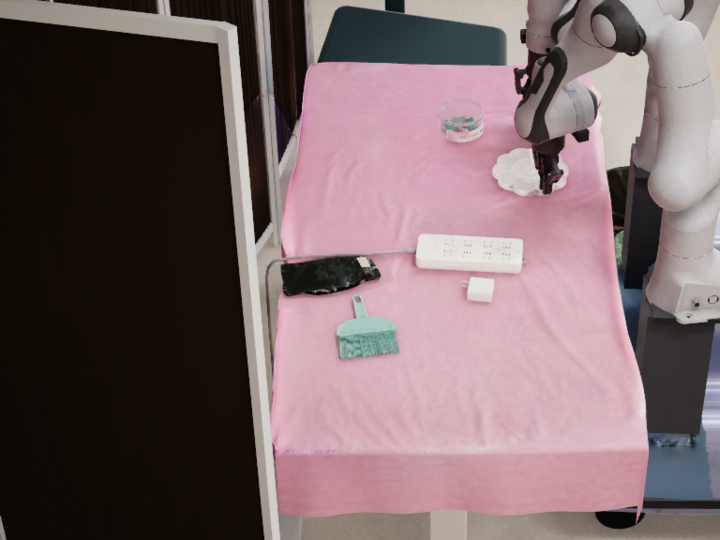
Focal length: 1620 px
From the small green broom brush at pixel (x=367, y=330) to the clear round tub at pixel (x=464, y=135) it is 0.74 m.
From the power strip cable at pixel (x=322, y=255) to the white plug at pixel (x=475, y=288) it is 0.36 m.
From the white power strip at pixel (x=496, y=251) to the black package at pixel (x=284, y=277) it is 0.46 m.
